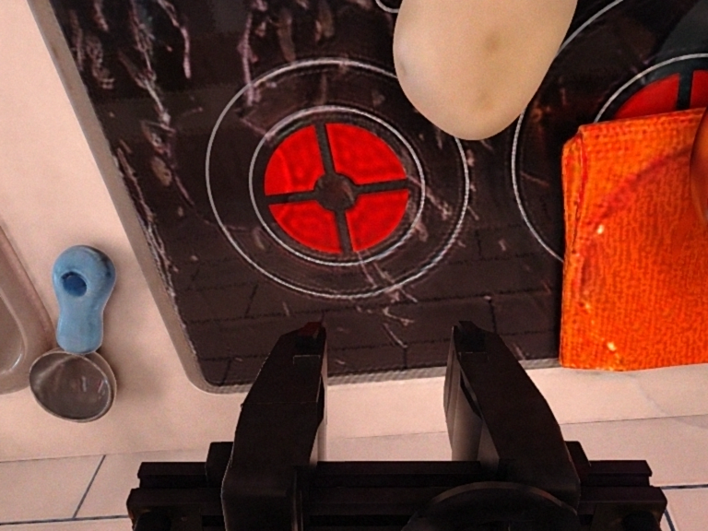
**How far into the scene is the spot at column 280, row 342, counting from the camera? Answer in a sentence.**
The camera is 146 mm from the spot at column 280, row 342.

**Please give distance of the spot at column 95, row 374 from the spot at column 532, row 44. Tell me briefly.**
About 226 mm, straight-line.

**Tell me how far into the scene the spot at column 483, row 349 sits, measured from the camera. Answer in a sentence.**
The depth is 142 mm.

